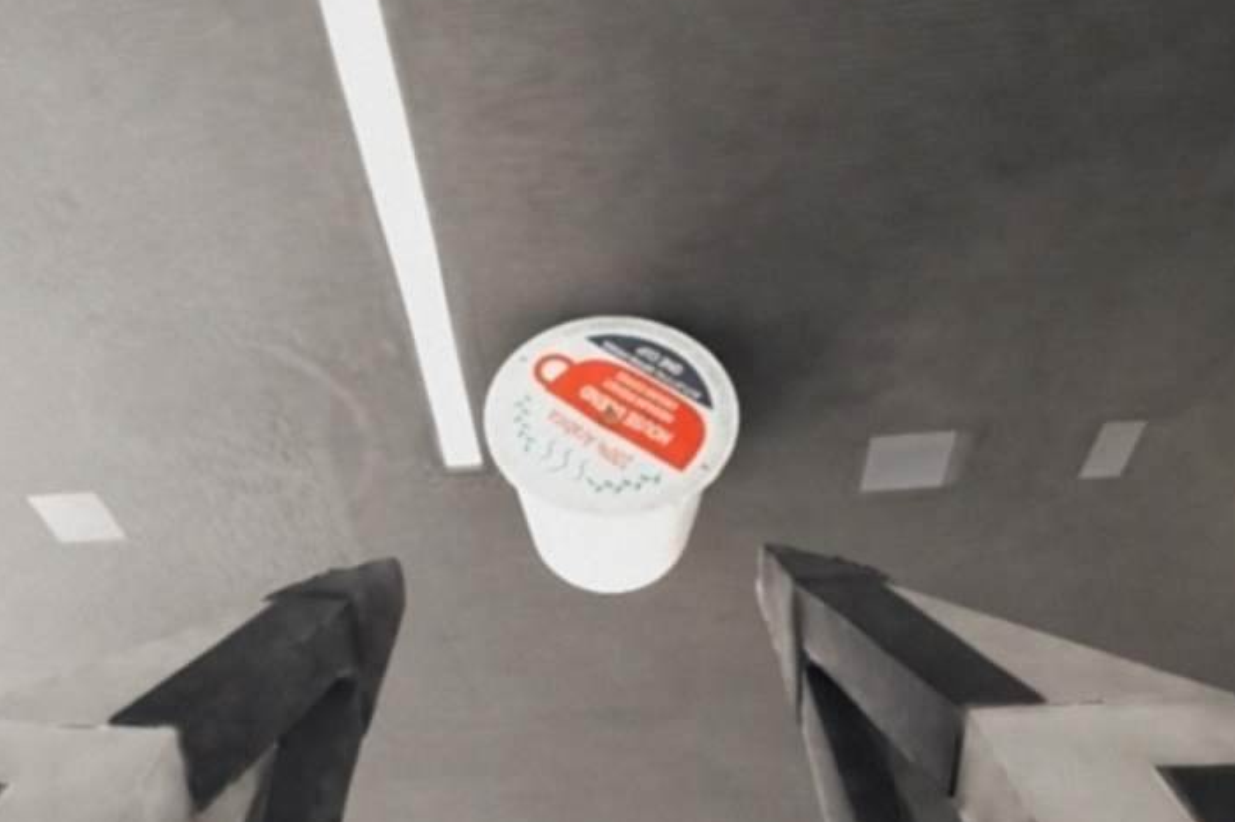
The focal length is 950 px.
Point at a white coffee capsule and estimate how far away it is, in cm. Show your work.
Pixel: (632, 427)
Endpoints: (543, 555), (658, 324)
Apparent span = √((658 - 543)² + (555 - 324)²) = 258 px
True span ≈ 5.6 cm
Distance from the camera = focal length · true span / apparent span = 950 · 5.6 / 258 = 20.6 cm
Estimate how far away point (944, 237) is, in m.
0.189
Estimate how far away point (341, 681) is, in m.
0.141
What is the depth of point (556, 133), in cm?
17.4
